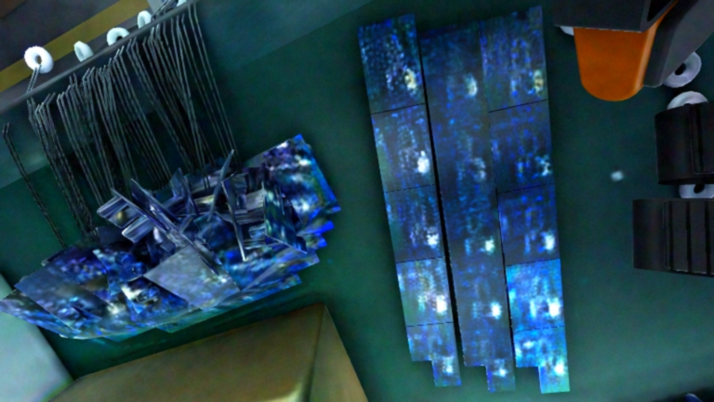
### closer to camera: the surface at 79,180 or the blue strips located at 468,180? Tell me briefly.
The blue strips located at 468,180 is the nearer one.

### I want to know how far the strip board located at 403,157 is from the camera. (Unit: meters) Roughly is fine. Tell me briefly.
The camera is 0.14 meters from the strip board located at 403,157.

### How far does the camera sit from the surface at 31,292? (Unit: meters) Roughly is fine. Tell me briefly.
I'd estimate 0.14 meters.

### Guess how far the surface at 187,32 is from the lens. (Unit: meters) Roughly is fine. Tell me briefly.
0.15 meters from the camera.

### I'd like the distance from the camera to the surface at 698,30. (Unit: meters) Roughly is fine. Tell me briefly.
Somewhere near 0.07 meters.

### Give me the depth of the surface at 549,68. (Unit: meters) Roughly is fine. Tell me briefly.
I'd estimate 0.14 meters.

